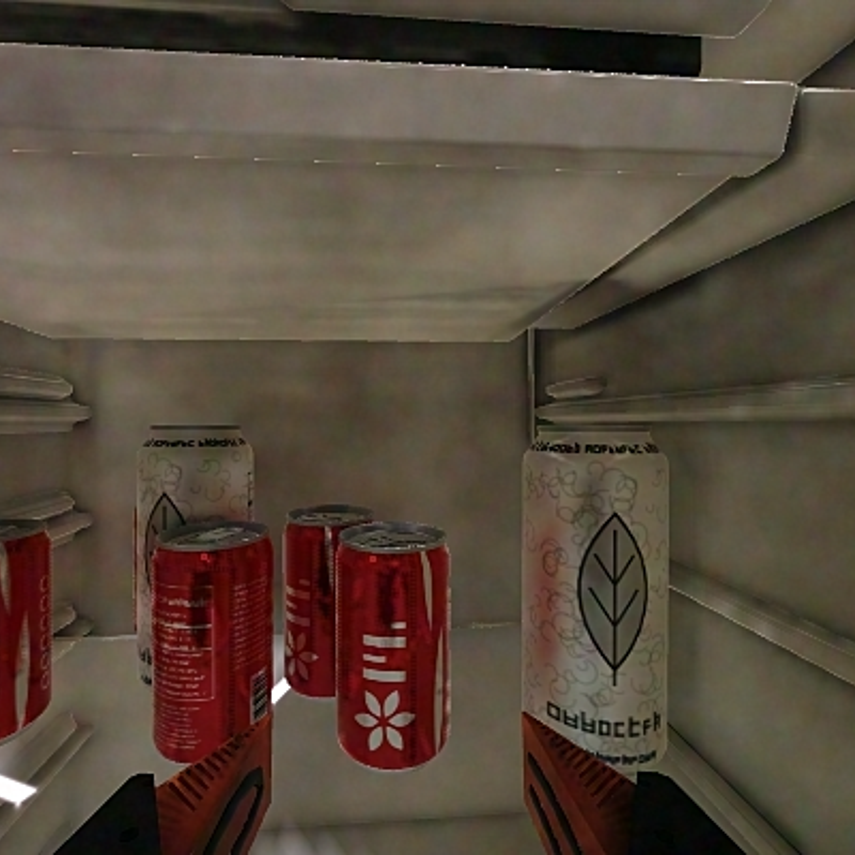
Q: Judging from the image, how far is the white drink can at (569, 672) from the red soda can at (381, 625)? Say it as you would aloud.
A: Nine centimetres.
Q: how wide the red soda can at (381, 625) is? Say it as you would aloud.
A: Five centimetres.
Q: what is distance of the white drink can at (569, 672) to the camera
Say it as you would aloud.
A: Twenty centimetres.
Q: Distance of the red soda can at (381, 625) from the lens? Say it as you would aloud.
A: Twenty centimetres.
